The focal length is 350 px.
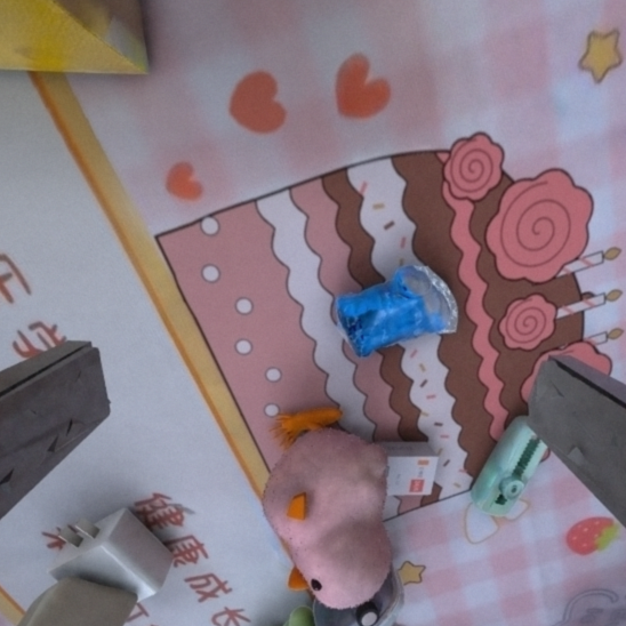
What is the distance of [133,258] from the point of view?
17.7 cm

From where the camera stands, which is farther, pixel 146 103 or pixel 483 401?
pixel 483 401

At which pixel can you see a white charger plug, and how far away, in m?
(123, 542), 0.201 m

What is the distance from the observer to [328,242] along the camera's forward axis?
0.177 meters

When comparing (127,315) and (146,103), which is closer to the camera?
(146,103)

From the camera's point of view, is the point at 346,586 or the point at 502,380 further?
the point at 502,380

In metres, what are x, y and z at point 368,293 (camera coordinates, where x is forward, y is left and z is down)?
(0.172, -0.027, -0.009)

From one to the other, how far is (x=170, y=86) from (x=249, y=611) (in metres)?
0.327

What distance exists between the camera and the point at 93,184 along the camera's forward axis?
0.167 metres

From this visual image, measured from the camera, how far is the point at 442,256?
18.1 cm

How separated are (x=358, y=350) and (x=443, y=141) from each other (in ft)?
0.345

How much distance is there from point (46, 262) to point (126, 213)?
1.83 inches

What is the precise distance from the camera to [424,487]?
0.205 meters

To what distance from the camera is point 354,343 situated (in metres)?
0.170

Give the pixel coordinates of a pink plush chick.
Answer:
(351, 536)

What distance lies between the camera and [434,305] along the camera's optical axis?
166 millimetres

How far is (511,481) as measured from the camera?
0.201 meters

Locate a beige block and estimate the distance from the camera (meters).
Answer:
[91,623], 0.182 meters

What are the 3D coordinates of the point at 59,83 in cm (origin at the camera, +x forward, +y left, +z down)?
(15.7, 10.4, -9.4)

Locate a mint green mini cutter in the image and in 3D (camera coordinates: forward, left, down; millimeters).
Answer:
[503, 491], at (202, -115, 108)

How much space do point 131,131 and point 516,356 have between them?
22.5cm
